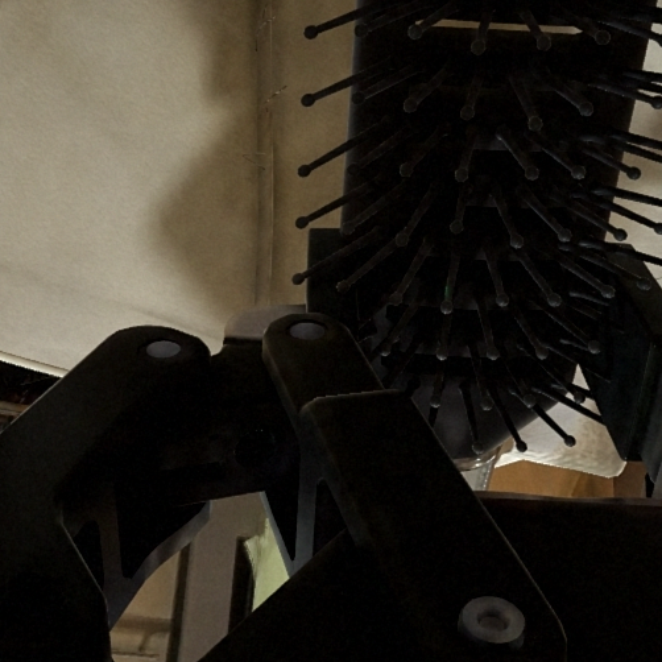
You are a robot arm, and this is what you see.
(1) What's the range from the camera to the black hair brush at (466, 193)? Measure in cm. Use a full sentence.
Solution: The black hair brush at (466, 193) lies at roughly 14.3cm from the camera.
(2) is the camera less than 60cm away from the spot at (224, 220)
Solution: Yes
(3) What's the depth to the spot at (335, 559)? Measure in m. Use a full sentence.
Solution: From where the picture was taken, the spot at (335, 559) is about 0.091m away.
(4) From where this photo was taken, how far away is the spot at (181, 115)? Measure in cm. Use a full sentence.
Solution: Seen from the camera, the spot at (181, 115) lies at a depth of 35.0cm.
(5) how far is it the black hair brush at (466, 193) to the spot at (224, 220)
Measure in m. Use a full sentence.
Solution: The 3D distance between the black hair brush at (466, 193) and the spot at (224, 220) comes to 0.215m.
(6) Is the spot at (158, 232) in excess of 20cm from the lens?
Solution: Yes
